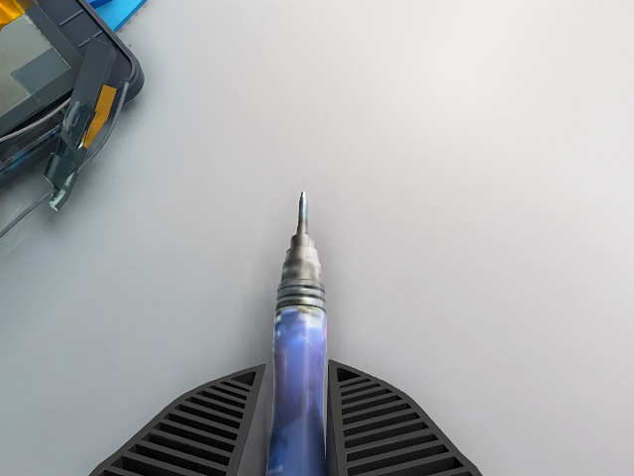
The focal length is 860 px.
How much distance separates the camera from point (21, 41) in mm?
214

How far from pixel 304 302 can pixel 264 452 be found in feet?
0.102

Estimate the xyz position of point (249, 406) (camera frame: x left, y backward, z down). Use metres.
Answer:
(0.012, -0.153, 0.030)

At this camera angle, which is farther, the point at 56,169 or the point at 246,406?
the point at 56,169

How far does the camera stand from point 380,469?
13.4 cm

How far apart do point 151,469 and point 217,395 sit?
22 millimetres

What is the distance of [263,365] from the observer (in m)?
0.166

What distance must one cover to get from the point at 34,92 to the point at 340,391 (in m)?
0.110

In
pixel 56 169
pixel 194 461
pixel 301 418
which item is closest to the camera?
pixel 194 461

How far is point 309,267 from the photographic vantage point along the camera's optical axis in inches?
7.17

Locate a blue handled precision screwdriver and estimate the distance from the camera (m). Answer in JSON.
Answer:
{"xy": [304, 274], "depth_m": 0.181}

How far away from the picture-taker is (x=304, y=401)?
171 mm

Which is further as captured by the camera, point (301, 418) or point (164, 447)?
point (301, 418)

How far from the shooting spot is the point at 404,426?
14.5 centimetres

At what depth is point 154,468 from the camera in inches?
5.40

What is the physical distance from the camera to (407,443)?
0.143 m

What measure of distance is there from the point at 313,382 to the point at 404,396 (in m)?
0.025

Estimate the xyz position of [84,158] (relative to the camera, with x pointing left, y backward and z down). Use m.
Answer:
(0.055, -0.204, -0.019)
